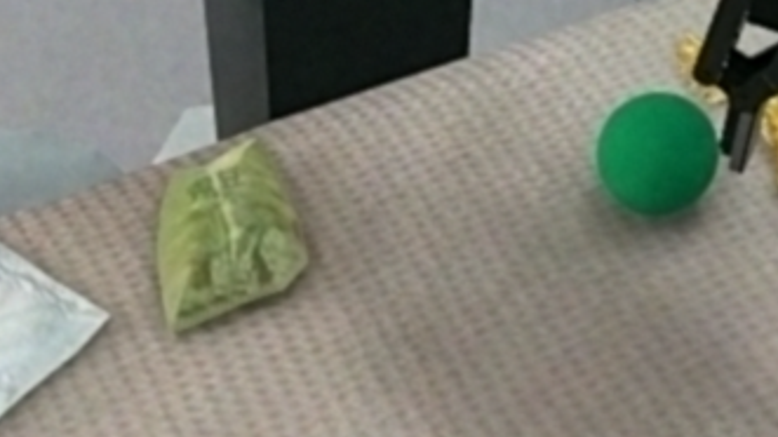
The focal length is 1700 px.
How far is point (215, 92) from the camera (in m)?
1.236
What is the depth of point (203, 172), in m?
0.882
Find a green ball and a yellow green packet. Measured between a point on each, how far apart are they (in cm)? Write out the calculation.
Green ball: at (666, 142), depth ≈ 85.6 cm
Yellow green packet: at (233, 259), depth ≈ 85.2 cm
Difference across the image ≈ 22.6 cm
Depth difference = 85.6 - 85.2 = 0.4 cm
Straight-line distance = √(difference across the image² + depth difference²) = √(22.6² + 0.4²) = 22.6 cm
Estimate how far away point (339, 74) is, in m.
1.086
